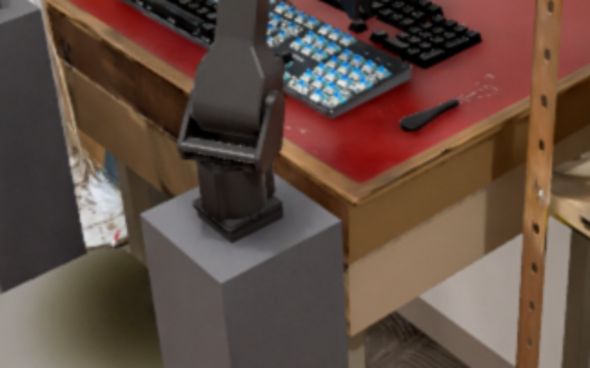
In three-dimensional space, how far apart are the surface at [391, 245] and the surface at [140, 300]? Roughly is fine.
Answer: 0.4 m
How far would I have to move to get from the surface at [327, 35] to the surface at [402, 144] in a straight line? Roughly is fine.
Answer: 0.2 m
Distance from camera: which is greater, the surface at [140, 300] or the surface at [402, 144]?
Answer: The surface at [140, 300] is further.
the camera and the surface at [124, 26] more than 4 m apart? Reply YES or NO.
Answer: NO
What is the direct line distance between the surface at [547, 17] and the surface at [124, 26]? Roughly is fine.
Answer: 0.6 m
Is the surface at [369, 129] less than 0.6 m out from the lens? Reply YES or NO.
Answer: NO
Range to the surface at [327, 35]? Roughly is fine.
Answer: It's roughly 1.4 m from the lens.
